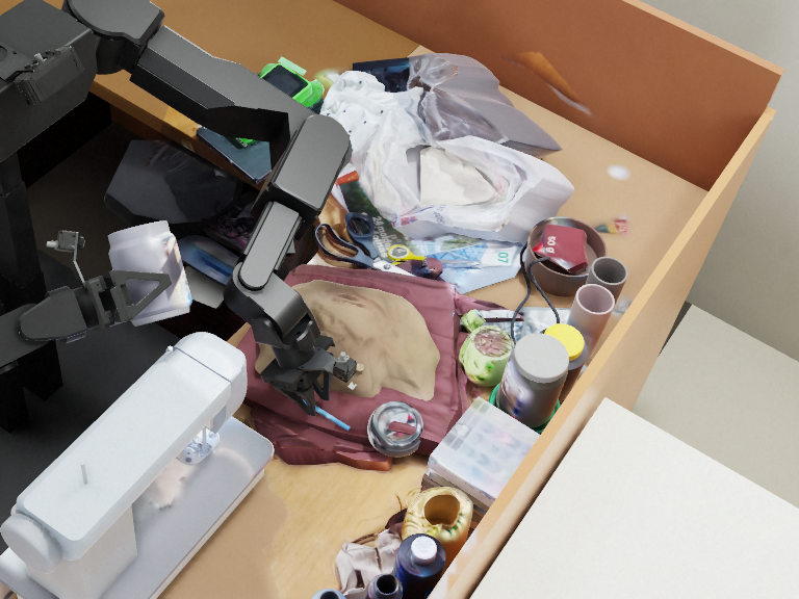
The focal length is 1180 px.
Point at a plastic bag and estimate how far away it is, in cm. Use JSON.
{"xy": [388, 186], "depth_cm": 197.0}
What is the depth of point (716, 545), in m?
1.686
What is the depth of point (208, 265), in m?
2.326
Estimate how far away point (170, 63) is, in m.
1.721
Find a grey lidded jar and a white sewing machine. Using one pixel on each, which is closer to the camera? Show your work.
Grey lidded jar: pixel (533, 413), depth ≈ 173.0 cm
White sewing machine: pixel (142, 484), depth ≈ 139.9 cm
Comparison: 139.9 < 173.0
Closer: white sewing machine
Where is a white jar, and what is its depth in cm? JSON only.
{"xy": [138, 249], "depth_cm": 154.8}
